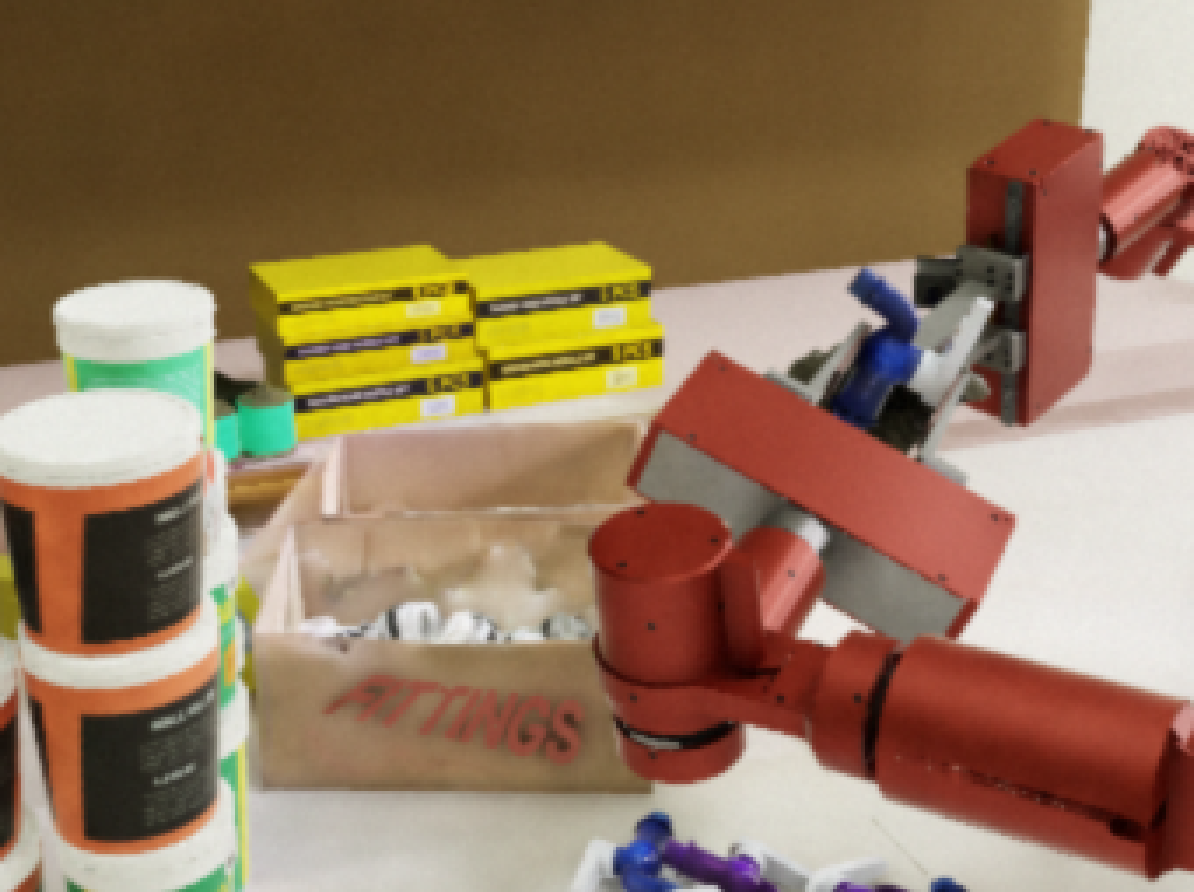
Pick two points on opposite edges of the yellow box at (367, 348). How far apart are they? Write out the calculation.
Actual span ≈ 22.1 cm
Endpoints: (255, 348), (471, 348)
Span in pixels = 471 - 255 = 216 px
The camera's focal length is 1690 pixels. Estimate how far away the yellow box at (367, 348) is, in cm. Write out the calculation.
Distance = focal length · actual span / span in pixels = 1690 · 22.1 / 216 = 172.9 cm
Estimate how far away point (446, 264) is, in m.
1.725
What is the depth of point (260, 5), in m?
1.891
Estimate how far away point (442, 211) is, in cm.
203.0
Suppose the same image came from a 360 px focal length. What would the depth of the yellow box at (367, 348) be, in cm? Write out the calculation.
Distance = focal length · actual span / span in pixels = 360 · 22.1 / 216 = 36.8 cm
